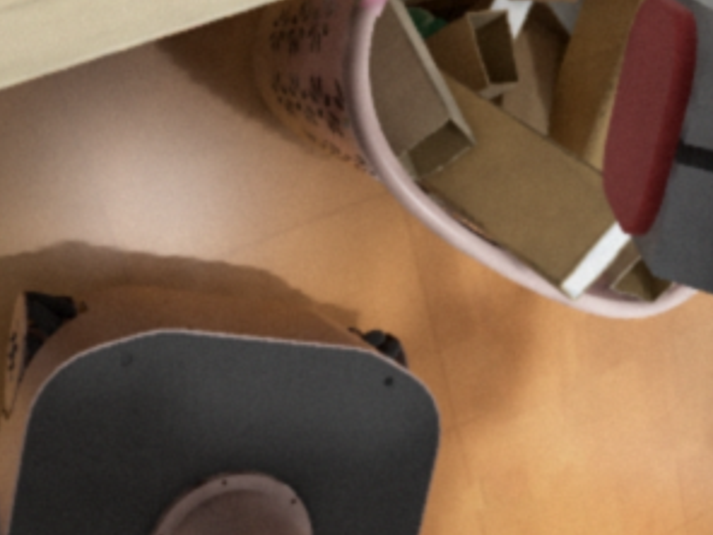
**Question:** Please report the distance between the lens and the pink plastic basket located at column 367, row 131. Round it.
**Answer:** 74cm

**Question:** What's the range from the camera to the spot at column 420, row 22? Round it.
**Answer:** 98cm

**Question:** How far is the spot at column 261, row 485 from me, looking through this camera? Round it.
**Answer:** 98cm

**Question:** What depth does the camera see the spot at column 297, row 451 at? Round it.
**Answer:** 100cm

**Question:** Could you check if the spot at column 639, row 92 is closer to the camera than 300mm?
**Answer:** yes

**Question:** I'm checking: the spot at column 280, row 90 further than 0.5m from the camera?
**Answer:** yes

